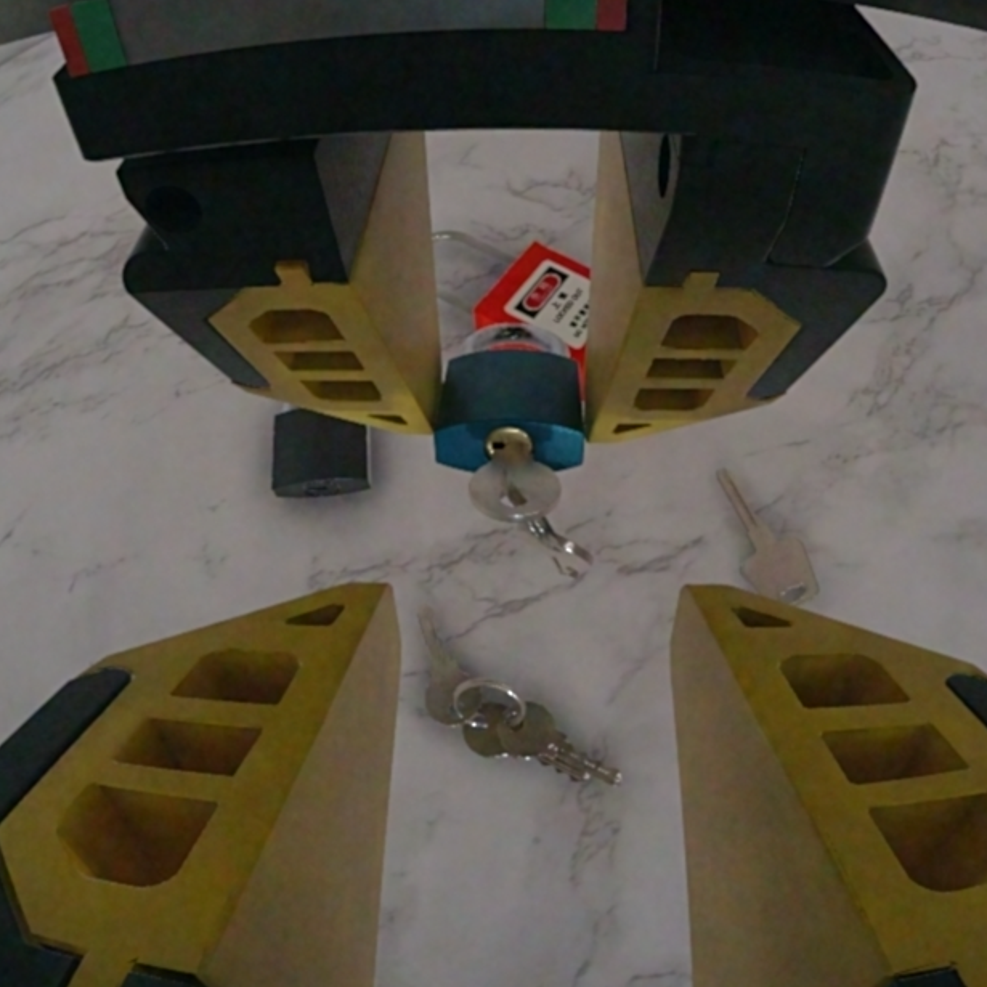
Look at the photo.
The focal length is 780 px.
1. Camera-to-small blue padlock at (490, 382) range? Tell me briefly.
13.2 centimeters, roughly.
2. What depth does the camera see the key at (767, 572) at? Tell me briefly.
Roughly 23.4 centimeters.
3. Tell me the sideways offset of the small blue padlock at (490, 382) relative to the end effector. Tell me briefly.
My estimate is 0.8 centimeters left.
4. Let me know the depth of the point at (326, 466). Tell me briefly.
It's about 24.0 centimeters away.
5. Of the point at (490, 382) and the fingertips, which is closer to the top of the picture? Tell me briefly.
The point at (490, 382) is nearer the top of the picture than the fingertips.
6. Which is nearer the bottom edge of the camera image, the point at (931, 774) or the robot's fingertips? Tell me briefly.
The point at (931, 774) is closer to the bottom edge than the robot's fingertips.
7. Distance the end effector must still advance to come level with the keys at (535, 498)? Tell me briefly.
1.9 centimeters or so.
